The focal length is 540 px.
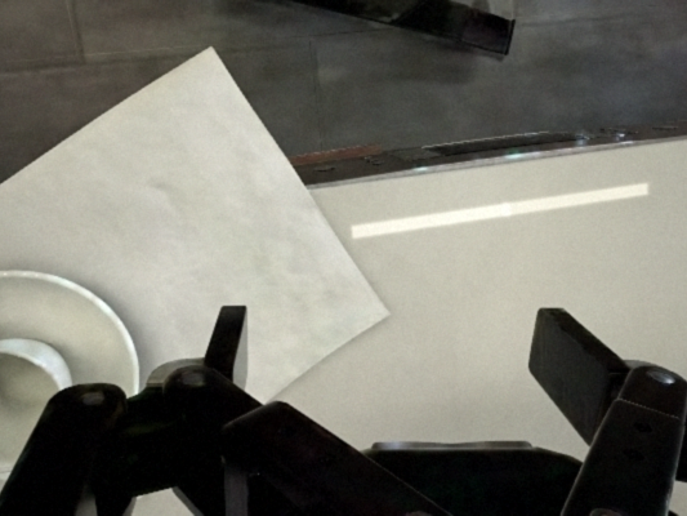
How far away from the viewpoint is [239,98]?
29.7 cm

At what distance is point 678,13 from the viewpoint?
4.264 ft

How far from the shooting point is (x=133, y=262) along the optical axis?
0.979 ft

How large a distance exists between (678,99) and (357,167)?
1.272 meters

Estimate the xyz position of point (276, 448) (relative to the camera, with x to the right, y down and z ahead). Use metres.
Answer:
(-0.010, 0.030, 0.084)

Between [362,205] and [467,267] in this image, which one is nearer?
[362,205]

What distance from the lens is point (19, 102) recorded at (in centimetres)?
102.4

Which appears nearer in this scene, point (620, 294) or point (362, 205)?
point (362, 205)

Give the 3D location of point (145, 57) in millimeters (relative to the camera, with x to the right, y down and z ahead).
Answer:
(-395, -399, 1060)

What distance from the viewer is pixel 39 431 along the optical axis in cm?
9.1

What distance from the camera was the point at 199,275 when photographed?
0.309m

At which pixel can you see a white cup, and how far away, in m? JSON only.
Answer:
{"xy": [3, 385], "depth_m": 0.286}

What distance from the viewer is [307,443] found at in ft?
0.279

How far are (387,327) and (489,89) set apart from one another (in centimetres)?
102.8

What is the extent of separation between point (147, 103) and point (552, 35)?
119.2cm

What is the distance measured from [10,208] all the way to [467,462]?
280mm

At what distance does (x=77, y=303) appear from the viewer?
0.285m

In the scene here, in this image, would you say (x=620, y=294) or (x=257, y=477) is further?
(x=620, y=294)
